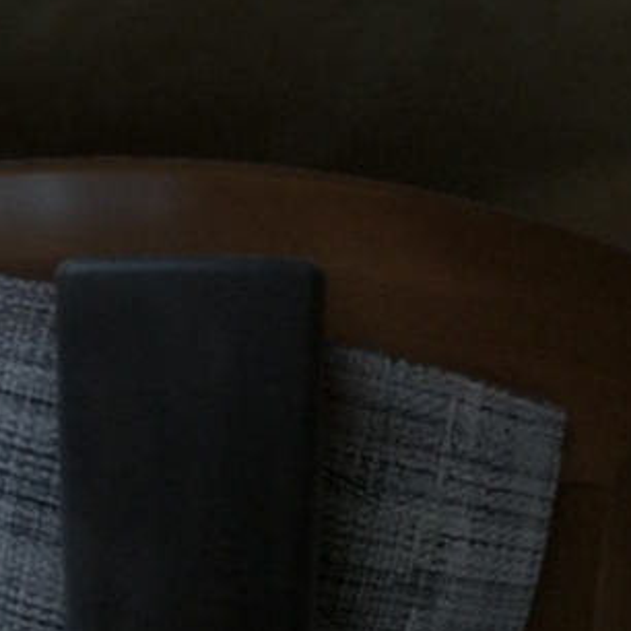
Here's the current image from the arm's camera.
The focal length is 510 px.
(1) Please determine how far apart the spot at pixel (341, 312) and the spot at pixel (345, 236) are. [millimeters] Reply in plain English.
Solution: That's roughly 21 millimeters.
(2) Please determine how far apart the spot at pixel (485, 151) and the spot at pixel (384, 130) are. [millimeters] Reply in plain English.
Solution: That's roughly 52 millimeters.
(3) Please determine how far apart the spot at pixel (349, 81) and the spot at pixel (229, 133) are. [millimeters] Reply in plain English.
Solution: That's roughly 64 millimeters.
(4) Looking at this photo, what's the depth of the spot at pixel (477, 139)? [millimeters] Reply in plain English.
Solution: Estimated at 231 millimeters.
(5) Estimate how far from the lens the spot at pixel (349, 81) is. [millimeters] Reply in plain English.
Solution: 202 millimeters from the camera.
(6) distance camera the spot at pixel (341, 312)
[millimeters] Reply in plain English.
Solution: The camera is 124 millimeters from the spot at pixel (341, 312).
